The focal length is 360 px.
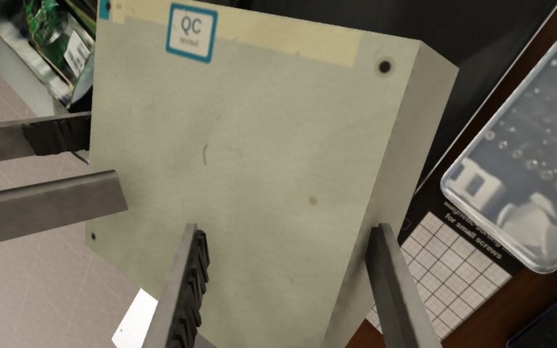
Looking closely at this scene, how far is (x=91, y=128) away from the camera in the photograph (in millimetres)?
196

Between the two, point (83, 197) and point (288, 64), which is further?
point (83, 197)

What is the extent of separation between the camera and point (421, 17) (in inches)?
11.13

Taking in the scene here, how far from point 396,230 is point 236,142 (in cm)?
10.2

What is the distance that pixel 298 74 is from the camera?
124 mm

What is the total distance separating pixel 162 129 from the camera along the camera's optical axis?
0.165 metres

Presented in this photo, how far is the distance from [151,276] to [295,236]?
94 mm

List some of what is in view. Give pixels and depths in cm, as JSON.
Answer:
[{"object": "green circuit board", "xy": [48, 25], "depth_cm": 39.2}]

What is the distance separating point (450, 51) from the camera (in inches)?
10.84

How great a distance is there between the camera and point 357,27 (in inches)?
12.07

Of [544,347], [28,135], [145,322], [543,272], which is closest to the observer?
[28,135]

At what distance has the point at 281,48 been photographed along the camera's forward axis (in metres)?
0.126

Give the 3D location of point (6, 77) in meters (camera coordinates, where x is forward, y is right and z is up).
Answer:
(0.496, -0.375, 0.133)

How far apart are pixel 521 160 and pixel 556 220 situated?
1.80 inches

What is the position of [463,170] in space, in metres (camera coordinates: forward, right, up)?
(0.272, 0.139, 0.003)

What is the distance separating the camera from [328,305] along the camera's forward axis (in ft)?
0.431

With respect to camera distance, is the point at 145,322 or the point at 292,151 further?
the point at 145,322

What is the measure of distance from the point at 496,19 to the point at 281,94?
21.9 centimetres
